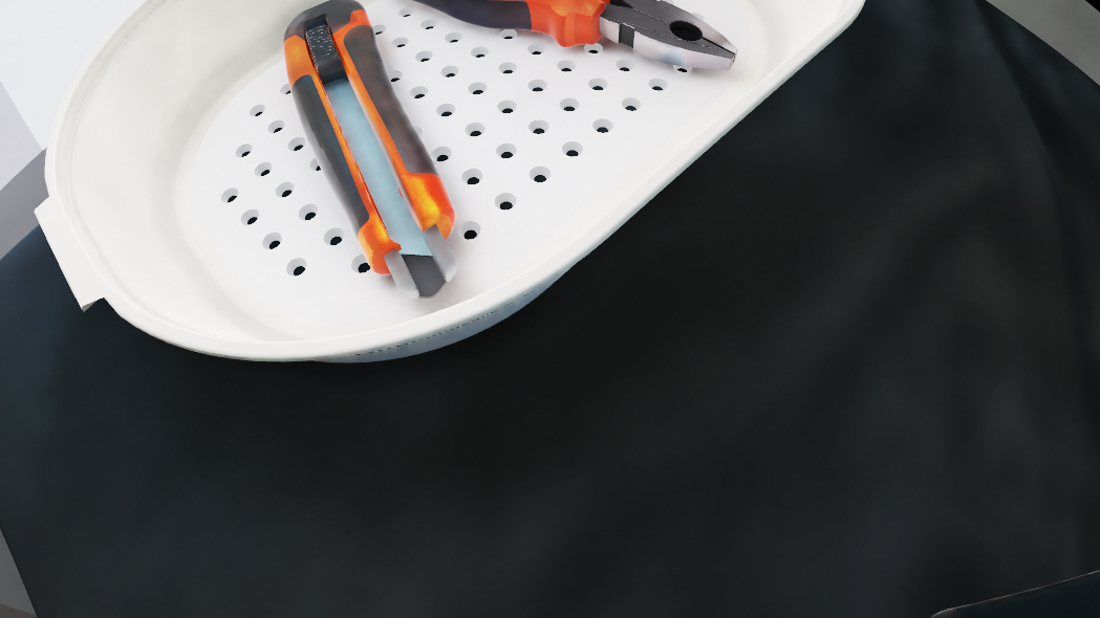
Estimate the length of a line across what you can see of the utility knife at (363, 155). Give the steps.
Real size ≈ 3.3 cm
Edges: (324, 173), (417, 132)
Size in the image = √((417 - 324)² + (173 - 132)²) = 102 px
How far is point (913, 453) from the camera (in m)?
0.17
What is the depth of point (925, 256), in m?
0.19
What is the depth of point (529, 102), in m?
0.23
